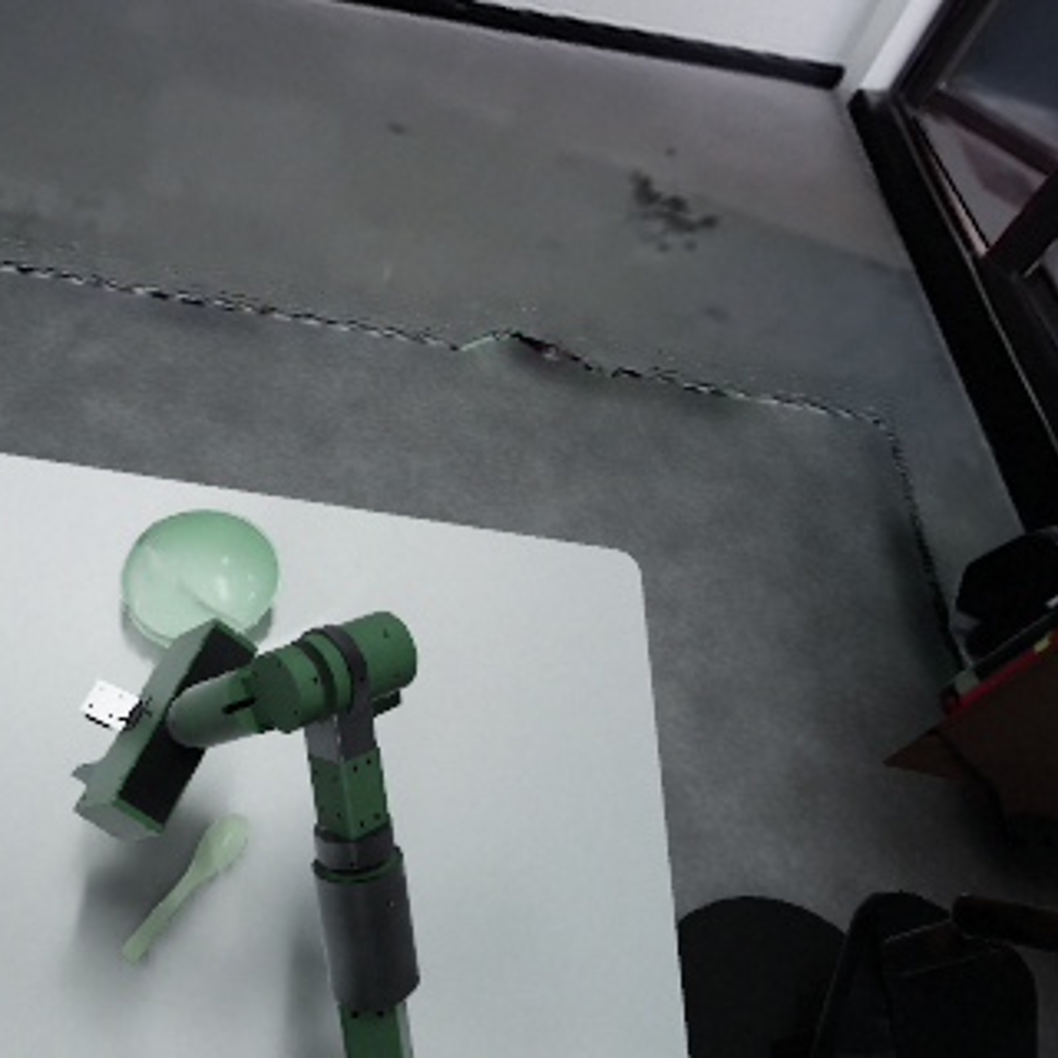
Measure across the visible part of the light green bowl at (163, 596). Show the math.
Real size ≈ 16.3 cm
Opposite edges: (119, 588), (280, 560)
Size in pixels = sqrt((280 - 119)^2 + (588 - 560)^2) = 163 px
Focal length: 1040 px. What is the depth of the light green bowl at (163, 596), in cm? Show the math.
Depth = focal length * real size / size in pixels = 1040 * 16.3 / 163 = 104.0 cm
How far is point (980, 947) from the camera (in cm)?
114.7
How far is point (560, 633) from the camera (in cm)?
114.1
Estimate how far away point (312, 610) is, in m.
1.104
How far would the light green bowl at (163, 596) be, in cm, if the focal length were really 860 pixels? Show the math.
Depth = focal length * real size / size in pixels = 860 * 16.3 / 163 = 86.0 cm
